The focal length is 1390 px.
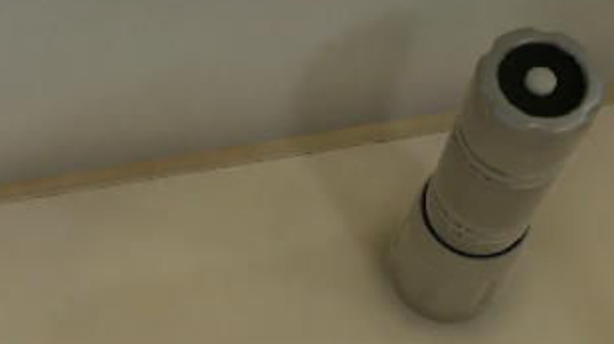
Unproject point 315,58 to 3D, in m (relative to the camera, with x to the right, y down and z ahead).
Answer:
(0.002, -0.029, 0.360)

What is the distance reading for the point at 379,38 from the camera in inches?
14.11

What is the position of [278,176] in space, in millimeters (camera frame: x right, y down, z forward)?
(-8, 1, 394)

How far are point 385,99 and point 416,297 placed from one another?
57mm

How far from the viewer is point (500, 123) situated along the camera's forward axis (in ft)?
0.944

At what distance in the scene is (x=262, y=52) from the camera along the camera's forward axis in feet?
1.151

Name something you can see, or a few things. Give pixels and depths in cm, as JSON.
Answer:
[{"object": "grey cylinder", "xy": [510, 82], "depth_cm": 29.2}, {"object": "grey flashlight", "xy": [448, 228], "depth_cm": 33.7}]

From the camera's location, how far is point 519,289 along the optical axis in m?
0.386

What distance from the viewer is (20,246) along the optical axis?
1.236 ft

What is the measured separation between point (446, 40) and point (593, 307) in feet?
0.275

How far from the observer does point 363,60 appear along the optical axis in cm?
36.7

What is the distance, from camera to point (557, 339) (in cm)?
38.1

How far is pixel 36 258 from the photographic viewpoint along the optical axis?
0.376m
